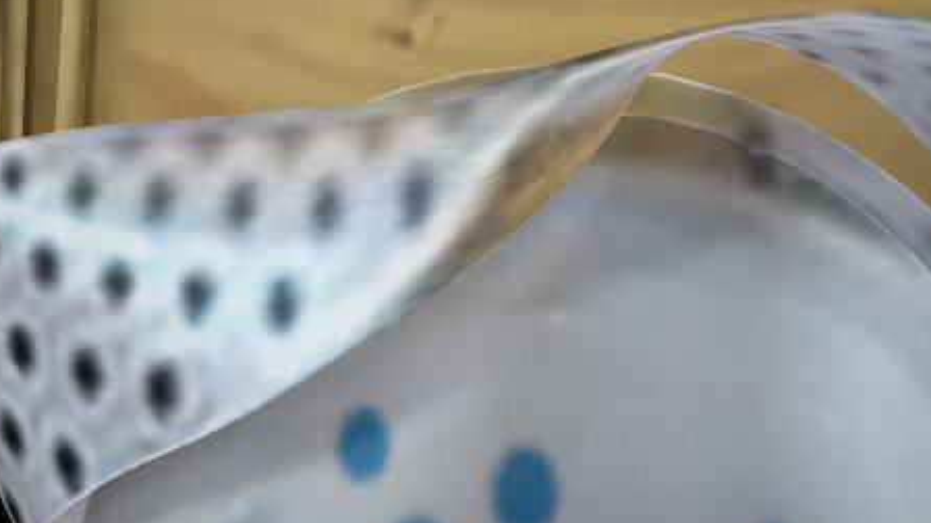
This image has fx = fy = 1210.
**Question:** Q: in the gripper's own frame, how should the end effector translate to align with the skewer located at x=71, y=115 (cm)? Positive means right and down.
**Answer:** (-6.0, -2.6)

